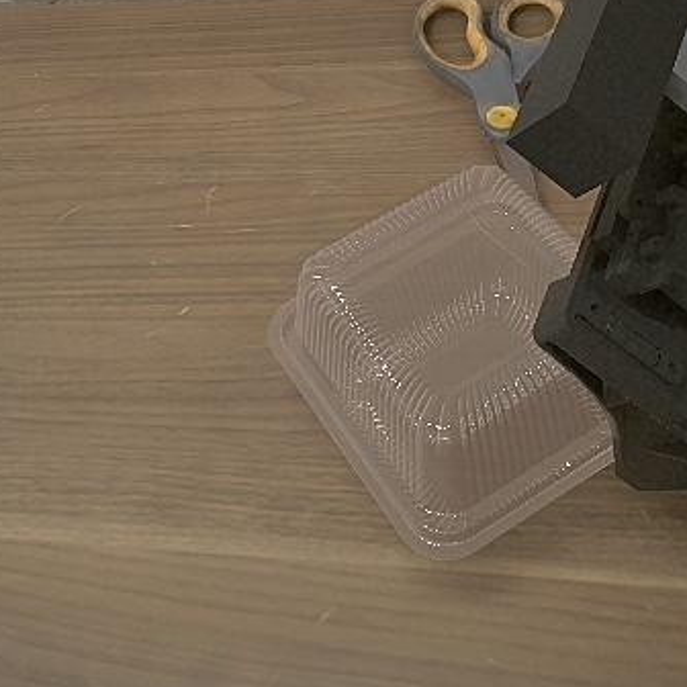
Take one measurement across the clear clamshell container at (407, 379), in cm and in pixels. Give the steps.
True size ≈ 12.2 cm
Edge pixels: (370, 216), (559, 496)
Apparent size = √((559 − 370)² + (496 − 216)²) = 338 px
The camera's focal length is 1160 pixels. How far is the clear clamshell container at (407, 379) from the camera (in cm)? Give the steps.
Depth = focal length × true size ÷ apparent size = 1160 × 12.2 ÷ 338 = 41.9 cm
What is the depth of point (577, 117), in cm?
28.5
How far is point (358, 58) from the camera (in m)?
0.64
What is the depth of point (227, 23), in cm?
68.3
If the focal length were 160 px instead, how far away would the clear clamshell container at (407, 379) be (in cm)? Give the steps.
Depth = focal length × true size ÷ apparent size = 160 × 12.2 ÷ 338 = 5.8 cm
